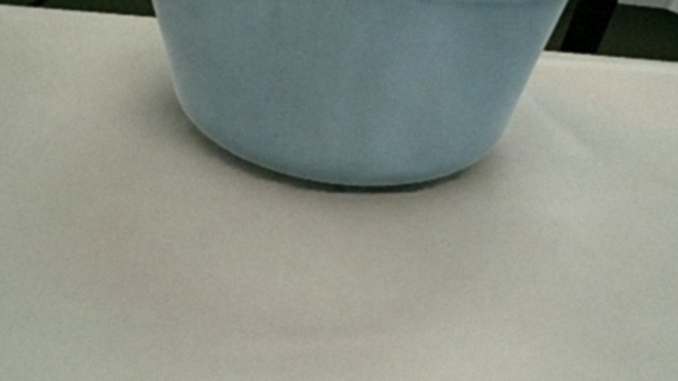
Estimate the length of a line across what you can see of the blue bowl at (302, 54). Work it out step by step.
Real size: about 8.5 cm
Edges: (167, 59), (537, 59)
Size in the image = 537 - 167 = 370 px
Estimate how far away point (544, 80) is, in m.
0.198
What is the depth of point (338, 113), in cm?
9.3
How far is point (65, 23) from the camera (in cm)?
17.8
